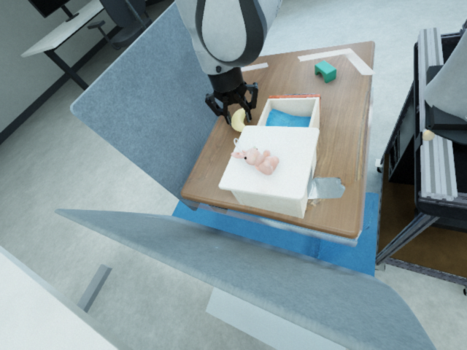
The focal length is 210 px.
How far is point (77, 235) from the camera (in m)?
1.531
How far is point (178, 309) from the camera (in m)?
1.020
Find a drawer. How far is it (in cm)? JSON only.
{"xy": [301, 108], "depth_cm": 46.2}
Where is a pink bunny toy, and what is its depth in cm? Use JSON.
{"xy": [272, 161], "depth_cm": 33.9}
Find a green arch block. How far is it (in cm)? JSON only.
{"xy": [329, 72], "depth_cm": 54.2}
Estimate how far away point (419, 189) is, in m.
0.381
